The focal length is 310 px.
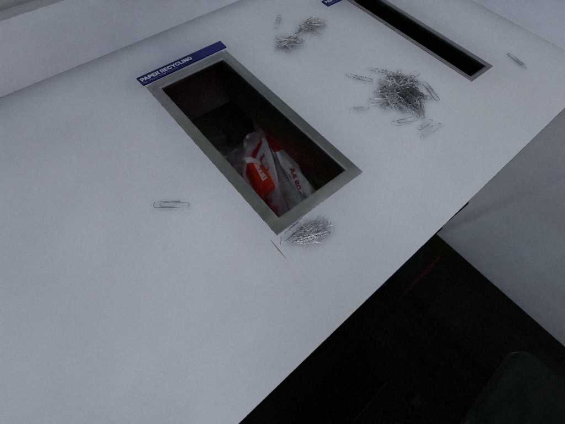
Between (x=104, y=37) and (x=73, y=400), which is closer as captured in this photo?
(x=73, y=400)

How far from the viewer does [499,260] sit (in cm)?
109.4

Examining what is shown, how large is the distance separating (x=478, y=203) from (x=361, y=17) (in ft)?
2.35

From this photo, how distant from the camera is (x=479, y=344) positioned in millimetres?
1166

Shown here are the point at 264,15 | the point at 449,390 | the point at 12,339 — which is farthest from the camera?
the point at 449,390

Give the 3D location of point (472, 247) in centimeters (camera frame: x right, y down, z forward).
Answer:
(70.2, 13.1, 115.5)

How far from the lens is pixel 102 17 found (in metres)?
0.52

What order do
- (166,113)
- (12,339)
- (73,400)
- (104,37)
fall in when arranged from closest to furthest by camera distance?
(73,400) → (12,339) → (166,113) → (104,37)

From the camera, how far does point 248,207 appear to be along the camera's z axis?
0.43 meters

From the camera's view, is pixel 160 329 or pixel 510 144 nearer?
pixel 160 329

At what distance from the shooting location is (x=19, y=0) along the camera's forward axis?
1.490 feet

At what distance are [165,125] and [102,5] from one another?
225mm

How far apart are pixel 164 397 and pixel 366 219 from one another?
31.5 centimetres

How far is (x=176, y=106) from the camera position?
50.7 cm

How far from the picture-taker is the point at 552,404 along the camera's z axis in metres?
0.41

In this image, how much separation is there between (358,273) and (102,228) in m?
0.33

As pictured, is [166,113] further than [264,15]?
No

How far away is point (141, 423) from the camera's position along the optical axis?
0.31 metres

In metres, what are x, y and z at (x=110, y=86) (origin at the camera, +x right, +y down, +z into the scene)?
(-0.288, -0.210, 0.524)

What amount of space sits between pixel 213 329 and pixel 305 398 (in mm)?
878

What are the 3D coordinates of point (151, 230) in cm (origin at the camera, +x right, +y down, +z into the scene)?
(-17.0, 2.4, 40.5)

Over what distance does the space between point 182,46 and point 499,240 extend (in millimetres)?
1098

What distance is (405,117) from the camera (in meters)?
0.52
